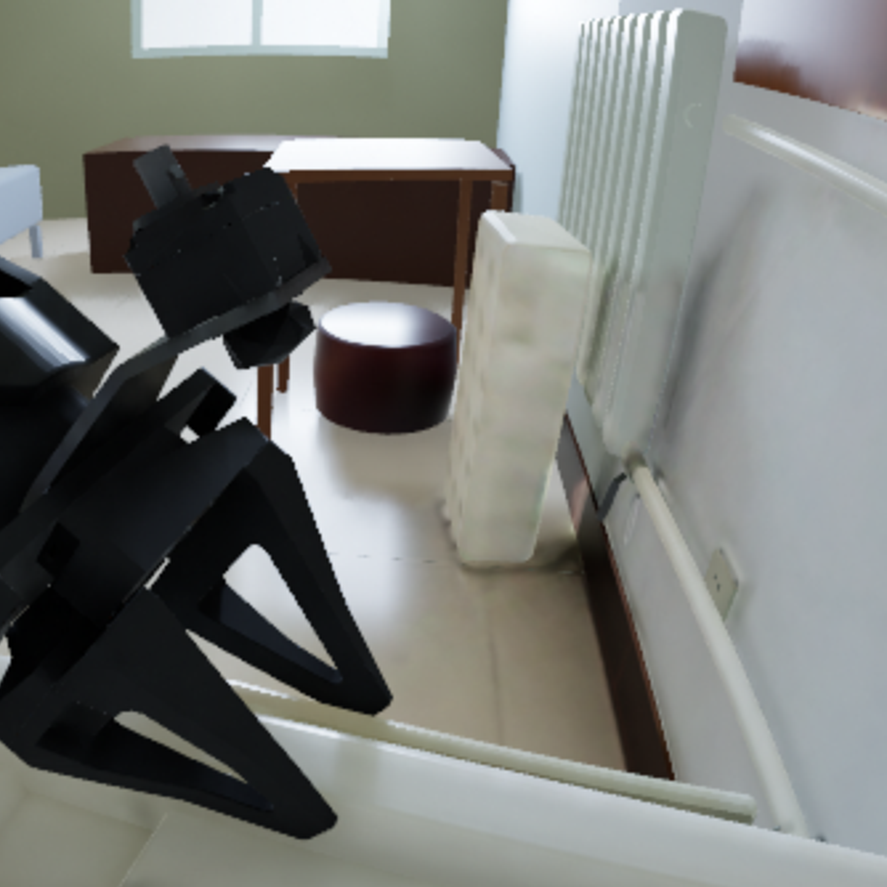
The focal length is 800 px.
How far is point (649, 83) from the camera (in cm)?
89.6
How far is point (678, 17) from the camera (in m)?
0.765
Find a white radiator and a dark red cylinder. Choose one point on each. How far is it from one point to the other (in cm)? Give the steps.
White radiator: pixel (620, 171), depth ≈ 105.6 cm
Dark red cylinder: pixel (404, 362), depth ≈ 177.9 cm
Difference across the image ≈ 31.3 cm
Depth difference = 177.9 - 105.6 = 72.3 cm
Total distance = √(difference across the image² + depth difference²) = √(31.3² + 72.3²) = 78.8 cm
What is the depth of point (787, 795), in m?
0.589
